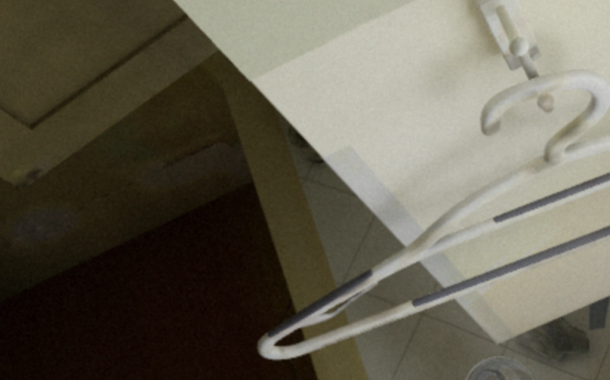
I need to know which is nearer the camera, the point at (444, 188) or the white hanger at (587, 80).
the white hanger at (587, 80)
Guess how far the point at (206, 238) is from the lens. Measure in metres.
2.65m
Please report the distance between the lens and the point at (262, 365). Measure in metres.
2.50m
